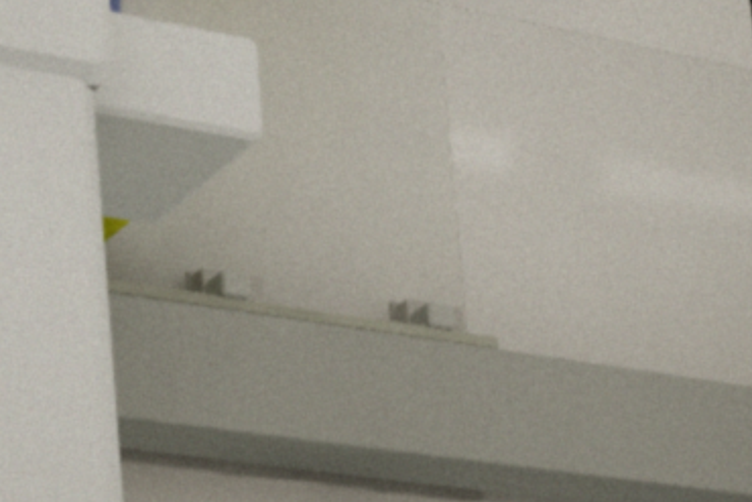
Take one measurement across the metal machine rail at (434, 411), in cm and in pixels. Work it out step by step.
Physical span ≈ 15.3 cm
Edges: (426, 483), (447, 304)
Span in pixels = √((447 − 426)² + (483 − 304)²) = 180 px
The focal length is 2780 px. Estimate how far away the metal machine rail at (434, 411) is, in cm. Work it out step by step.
Depth = focal length × physical span / span in pixels = 2780 × 15.3 / 180 = 236.3 cm
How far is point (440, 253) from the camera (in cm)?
248.6
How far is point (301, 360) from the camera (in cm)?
227.5
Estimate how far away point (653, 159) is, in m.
2.65
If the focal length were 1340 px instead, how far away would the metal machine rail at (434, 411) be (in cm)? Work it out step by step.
Depth = focal length × physical span / span in pixels = 1340 × 15.3 / 180 = 113.9 cm
